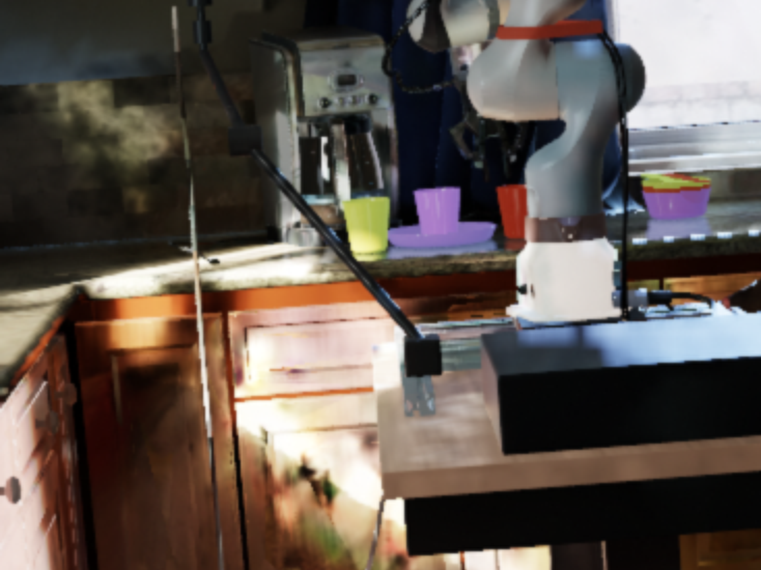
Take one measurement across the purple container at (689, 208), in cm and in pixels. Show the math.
Actual size ≈ 10.4 cm
Edges: (647, 207), (706, 202)
Size in the image = √((706 − 647)² + (207 − 202)²) = 59 px
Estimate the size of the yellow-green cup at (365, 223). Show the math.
Actual size ≈ 9.0 cm
Edges: (365, 197), (365, 252)
Size in the image = 252 − 197 = 55 px
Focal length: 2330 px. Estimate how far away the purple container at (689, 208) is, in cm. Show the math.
Distance = focal length × actual size ÷ size in the image = 2330 × 10.4 ÷ 59 = 410.7 cm
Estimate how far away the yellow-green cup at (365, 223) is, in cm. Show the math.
Distance = focal length × actual size ÷ size in the image = 2330 × 9.0 ÷ 55 = 381.3 cm
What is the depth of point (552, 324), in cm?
323.6
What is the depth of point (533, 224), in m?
3.36
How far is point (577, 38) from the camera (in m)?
4.17
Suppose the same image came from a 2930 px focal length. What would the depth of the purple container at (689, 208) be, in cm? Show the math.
Distance = focal length × actual size ÷ size in the image = 2930 × 10.4 ÷ 59 = 516.5 cm
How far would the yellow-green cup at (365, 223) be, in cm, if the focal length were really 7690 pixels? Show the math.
Distance = focal length × actual size ÷ size in the image = 7690 × 9.0 ÷ 55 = 1258.4 cm
